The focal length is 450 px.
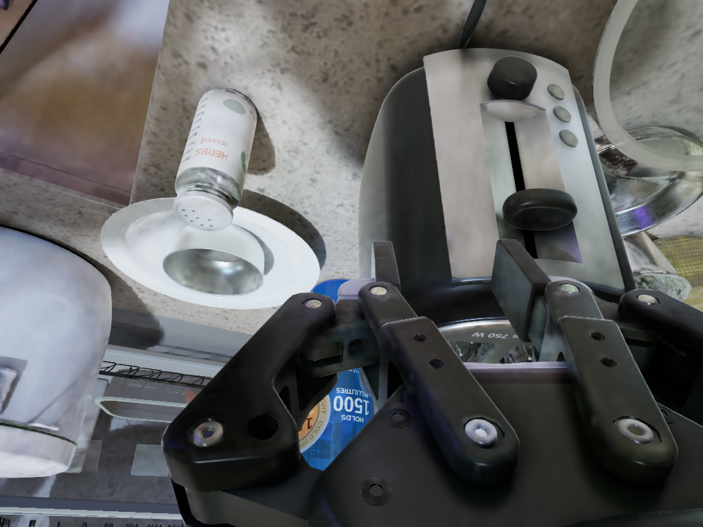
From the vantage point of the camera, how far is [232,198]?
31.3 centimetres

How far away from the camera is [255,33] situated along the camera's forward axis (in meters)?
0.307

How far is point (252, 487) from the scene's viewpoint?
0.081 m

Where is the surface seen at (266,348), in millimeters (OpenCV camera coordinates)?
(-20, 19, 104)

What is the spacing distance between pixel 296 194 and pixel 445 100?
0.209 m

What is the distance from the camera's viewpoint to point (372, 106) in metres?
0.356

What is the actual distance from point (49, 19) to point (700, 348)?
742 millimetres

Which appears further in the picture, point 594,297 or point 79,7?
point 79,7

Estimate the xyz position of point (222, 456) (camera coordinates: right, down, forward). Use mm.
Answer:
(-22, 33, 77)

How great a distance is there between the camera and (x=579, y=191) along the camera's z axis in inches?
9.84

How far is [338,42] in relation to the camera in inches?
12.22

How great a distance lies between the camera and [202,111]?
13.07 inches

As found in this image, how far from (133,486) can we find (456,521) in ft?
3.376

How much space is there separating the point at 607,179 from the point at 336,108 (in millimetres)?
256

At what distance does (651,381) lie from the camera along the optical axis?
0.124 m

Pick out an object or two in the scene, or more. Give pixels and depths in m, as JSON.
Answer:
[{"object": "spice shaker", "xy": [216, 171], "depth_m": 0.303}, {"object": "small round metal container", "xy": [194, 250], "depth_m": 0.539}, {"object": "black power cord", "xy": [476, 11], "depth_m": 0.283}]

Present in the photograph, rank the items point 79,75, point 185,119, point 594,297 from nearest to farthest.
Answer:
point 594,297 < point 185,119 < point 79,75

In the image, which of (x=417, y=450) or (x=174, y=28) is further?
(x=174, y=28)
